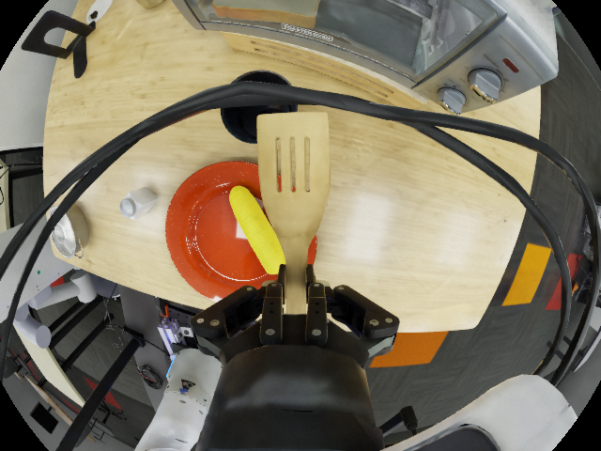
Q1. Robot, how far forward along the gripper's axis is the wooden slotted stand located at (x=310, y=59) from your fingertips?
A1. ~118 mm

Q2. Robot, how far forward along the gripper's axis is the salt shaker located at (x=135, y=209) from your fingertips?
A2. ~102 mm

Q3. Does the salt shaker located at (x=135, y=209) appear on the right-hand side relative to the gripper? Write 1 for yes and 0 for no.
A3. 0

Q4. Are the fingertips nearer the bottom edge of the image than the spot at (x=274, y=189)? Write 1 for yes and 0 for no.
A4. 1

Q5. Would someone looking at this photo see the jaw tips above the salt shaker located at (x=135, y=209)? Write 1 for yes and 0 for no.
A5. 0

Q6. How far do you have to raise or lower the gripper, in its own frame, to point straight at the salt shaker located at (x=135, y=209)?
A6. up: 46 mm

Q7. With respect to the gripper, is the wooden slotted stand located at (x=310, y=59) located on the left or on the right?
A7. right

